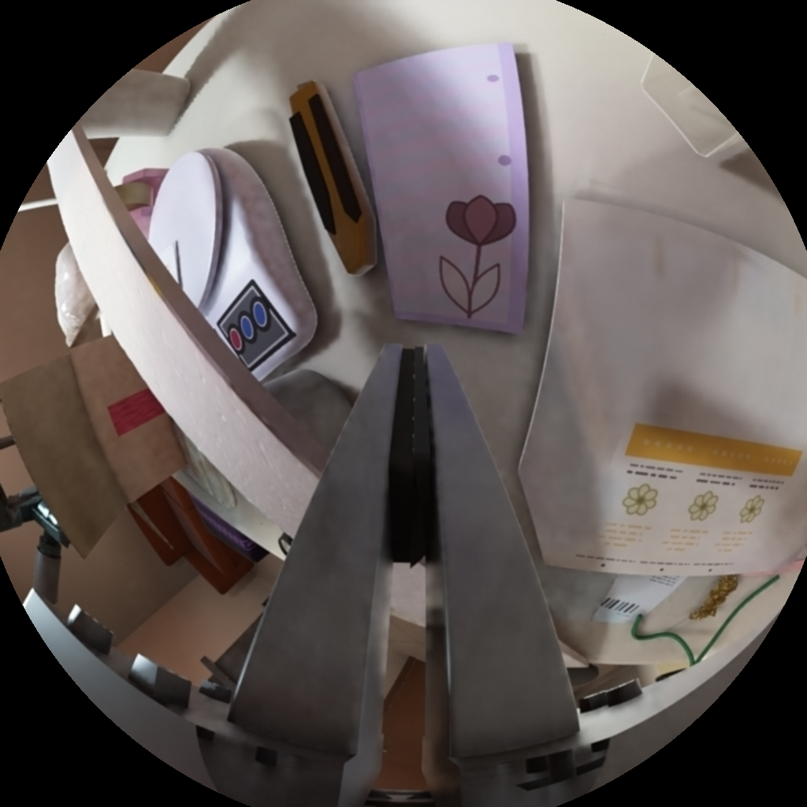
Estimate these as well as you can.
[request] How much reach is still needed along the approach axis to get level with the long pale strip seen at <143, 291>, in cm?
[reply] About 1.7 centimeters
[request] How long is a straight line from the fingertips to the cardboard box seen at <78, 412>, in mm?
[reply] About 447 millimeters
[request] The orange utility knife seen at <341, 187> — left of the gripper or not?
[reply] Yes
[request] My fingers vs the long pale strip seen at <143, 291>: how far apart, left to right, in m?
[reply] Left: 0.101 meters
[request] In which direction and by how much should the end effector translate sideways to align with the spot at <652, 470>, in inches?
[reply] Right: 4.9 inches
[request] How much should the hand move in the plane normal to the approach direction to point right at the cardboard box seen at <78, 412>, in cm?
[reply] Left: 42.7 centimeters; down: 8.4 centimeters
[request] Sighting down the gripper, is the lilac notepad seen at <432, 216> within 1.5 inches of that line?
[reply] No
